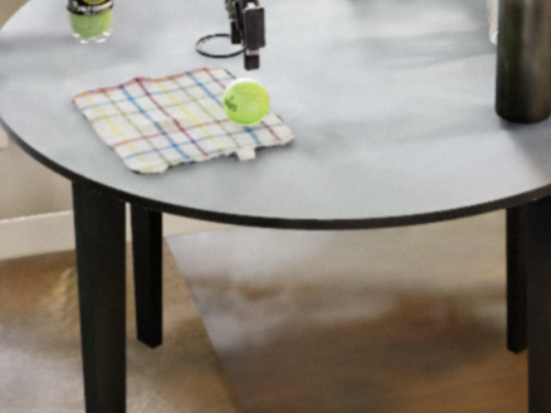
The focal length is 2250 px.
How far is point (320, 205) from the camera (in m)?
3.070
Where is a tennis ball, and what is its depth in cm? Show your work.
Position in the image: (250, 107)
Opposite edges: (245, 78), (245, 125)
Apparent span = 125 - 78 = 47 px
Real span: about 6.9 cm
Depth = focal length * real span / apparent span = 2250 * 6.9 / 47 = 330.3 cm
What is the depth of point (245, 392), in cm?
403.6
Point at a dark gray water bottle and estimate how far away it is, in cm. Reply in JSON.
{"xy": [517, 14], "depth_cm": 318.9}
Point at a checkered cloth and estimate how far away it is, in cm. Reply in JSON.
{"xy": [189, 131], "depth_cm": 326.5}
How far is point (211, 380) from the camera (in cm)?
406.3
